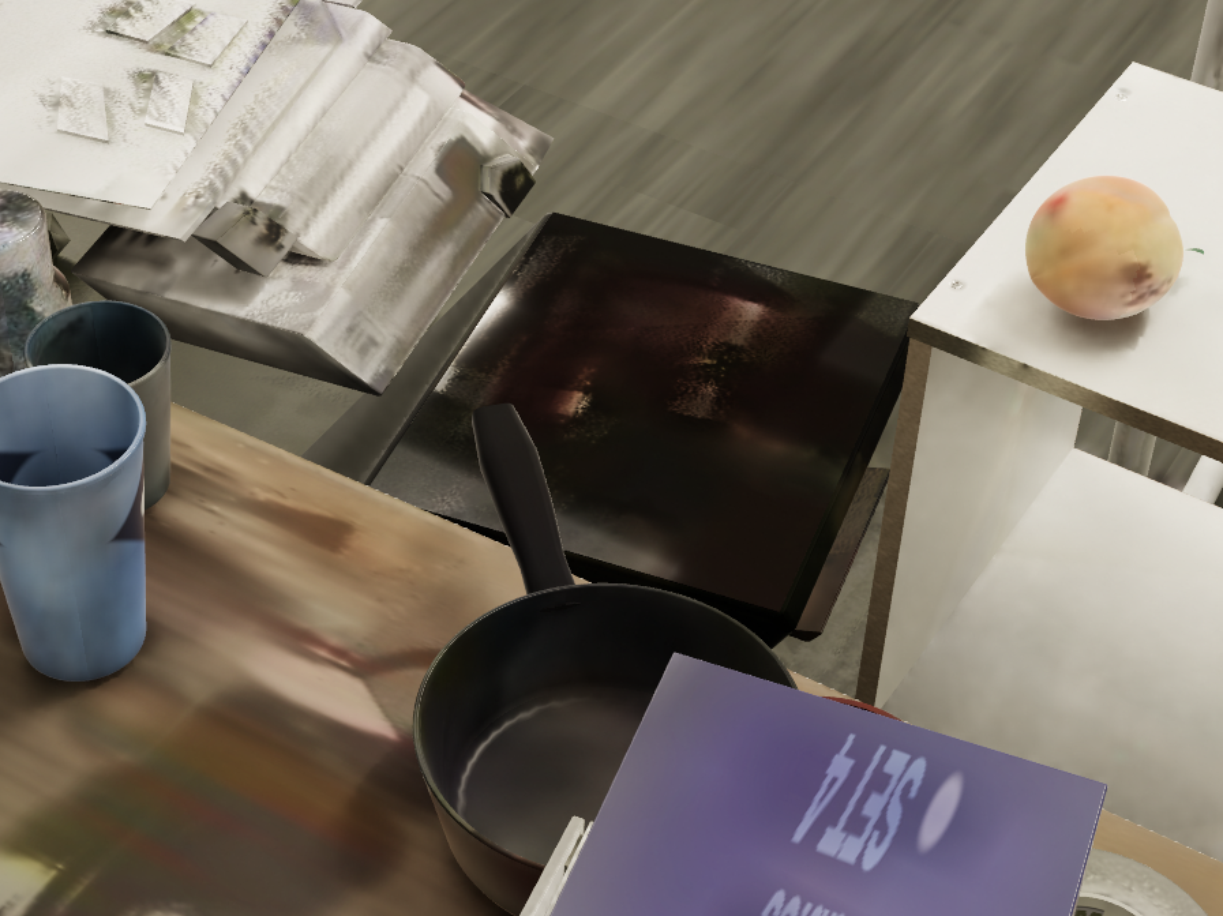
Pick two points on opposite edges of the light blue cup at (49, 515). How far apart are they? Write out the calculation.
True size ≈ 15.0 cm
Endpoints: (49, 365), (49, 677)
Size in the image = 677 − 365 = 312 px
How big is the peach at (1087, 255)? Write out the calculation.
True size ≈ 7.5 cm
Endpoints: (1033, 283), (1169, 215)
Size in the image = √((1169 − 1033)² + (283 − 215)²) = 152 px
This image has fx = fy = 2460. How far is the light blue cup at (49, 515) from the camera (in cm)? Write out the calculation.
Distance from the camera = focal length × true size / size in the image = 2460 × 15.0 / 312 = 118.3 cm
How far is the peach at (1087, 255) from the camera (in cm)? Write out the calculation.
Distance from the camera = focal length × true size / size in the image = 2460 × 7.5 / 152 = 121.4 cm
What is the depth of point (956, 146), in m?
2.863
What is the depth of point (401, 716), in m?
1.155
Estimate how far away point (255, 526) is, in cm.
125.1
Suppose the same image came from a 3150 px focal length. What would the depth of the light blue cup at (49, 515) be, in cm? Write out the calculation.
Distance from the camera = focal length × true size / size in the image = 3150 × 15.0 / 312 = 151.4 cm
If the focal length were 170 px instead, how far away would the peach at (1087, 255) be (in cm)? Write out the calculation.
Distance from the camera = focal length × true size / size in the image = 170 × 7.5 / 152 = 8.4 cm
